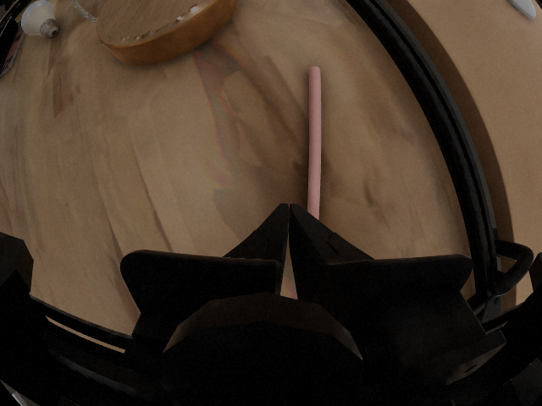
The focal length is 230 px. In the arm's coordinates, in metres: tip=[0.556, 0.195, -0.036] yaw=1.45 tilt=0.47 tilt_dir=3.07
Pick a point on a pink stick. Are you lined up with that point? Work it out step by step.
Pink stick: pixel (315, 79)
Spot straight below the gripper: (283, 209)
Offset right in the picture ≈ 0.020 m
Offset up in the picture ≈ 0.096 m
Picture right, in the arm's axes = (cos(yaw), sin(yaw)) = (cos(1.45), sin(1.45)) = (0.121, 0.993)
Picture up, in the arm's axes = (-sin(yaw), cos(yaw)) = (-0.993, 0.121)
Move = offset right × picture right + offset up × picture up = 0.020 × (0.121, 0.993) + 0.096 × (-0.993, 0.121) = (-0.093, 0.031) m
Goal = tip + move = (0.556, 0.195) + (-0.093, 0.031) = (0.463, 0.226) m
Distance to move = √((-0.093)² + 0.031²) = 0.098 m
Lined up (within 0.02 m)? 0.098 ≥ 0.02, so no
